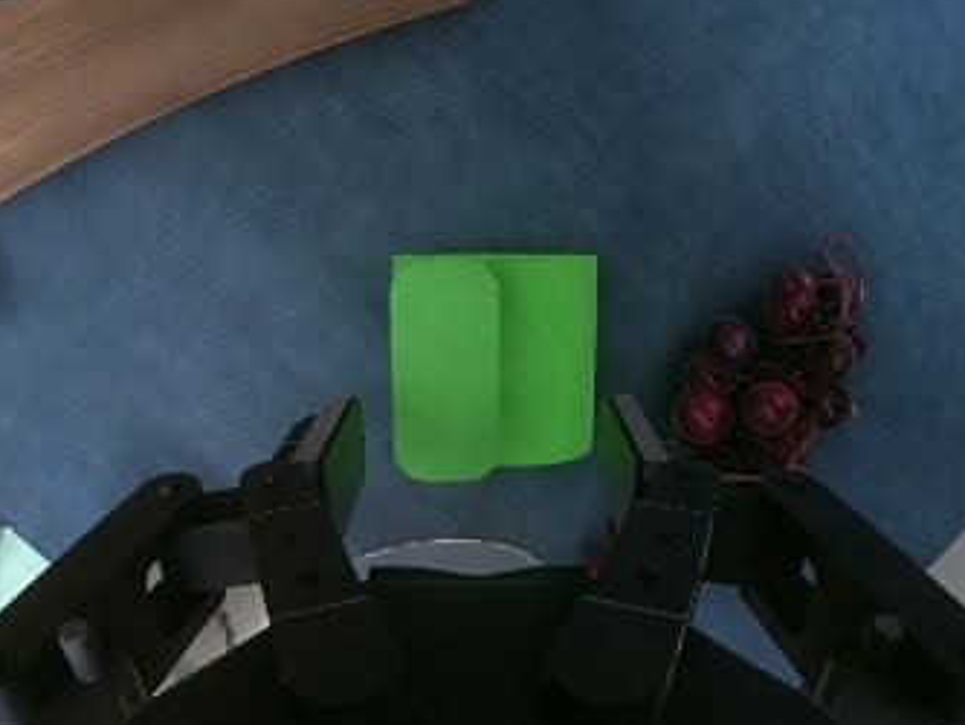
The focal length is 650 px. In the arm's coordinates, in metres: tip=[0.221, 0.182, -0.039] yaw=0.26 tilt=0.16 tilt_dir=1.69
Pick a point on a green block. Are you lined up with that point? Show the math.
Green block: at (531, 346)
Where the gripper would land: (480, 420)
Gap right in the picture ≈ 0.015 m
Gap up in the picture ≈ 0.017 m
Picture right, in the arm's axes = (cos(yaw), sin(yaw)) = (cos(0.26), sin(0.26)) = (0.966, 0.257)
Picture up, in the arm's axes = (-sin(yaw), cos(yaw)) = (-0.257, 0.966)
Move = gap right × picture right + gap up × picture up = 0.015 × (0.966, 0.257) + 0.017 × (-0.257, 0.966) = (0.010, 0.020) m
Target = tip + move = (0.221, 0.182) + (0.010, 0.020) = (0.231, 0.202) m
Length of the move = √(0.010² + 0.020²) = 0.022 m
Lined up (within 0.02 m)? 0.022 ≥ 0.02, so no
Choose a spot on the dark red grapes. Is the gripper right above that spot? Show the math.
Dark red grapes: at (815, 390)
Where the gripper would land: (480, 420)
Gap right in the picture ≈ 0.115 m
Gap up in the picture ≈ -0.001 m
Picture right, in the arm's axes = (cos(yaw), sin(yaw)) = (cos(0.26), sin(0.26)) = (0.966, 0.257)
Picture up, in the arm's axes = (-sin(yaw), cos(yaw)) = (-0.257, 0.966)
Move = gap right × picture right + gap up × picture up = 0.115 × (0.966, 0.257) + (-0.001) × (-0.257, 0.966) = (0.111, 0.029) m
Target = tip + move = (0.221, 0.182) + (0.111, 0.029) = (0.332, 0.211) m
Length of the move = √(0.111² + 0.029²) = 0.115 m
Lined up (within 0.02 m)? 0.115 ≥ 0.02, so no
